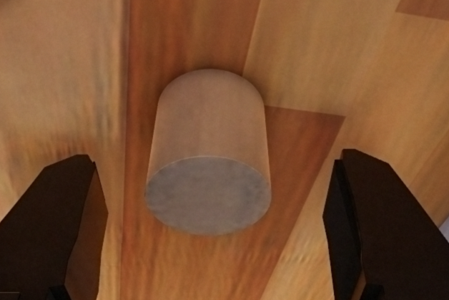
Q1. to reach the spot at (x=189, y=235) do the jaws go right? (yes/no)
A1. no

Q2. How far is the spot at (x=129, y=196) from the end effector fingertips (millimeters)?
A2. about 52 millimeters

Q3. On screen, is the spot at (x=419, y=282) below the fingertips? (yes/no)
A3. yes

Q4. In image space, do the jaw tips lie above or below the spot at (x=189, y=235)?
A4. above

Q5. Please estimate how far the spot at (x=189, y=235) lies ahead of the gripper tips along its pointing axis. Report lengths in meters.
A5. about 0.024 meters

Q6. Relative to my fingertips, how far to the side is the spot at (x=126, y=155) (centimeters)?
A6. left by 2.7 centimeters

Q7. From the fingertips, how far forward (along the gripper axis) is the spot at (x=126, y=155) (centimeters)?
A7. about 2.4 centimeters

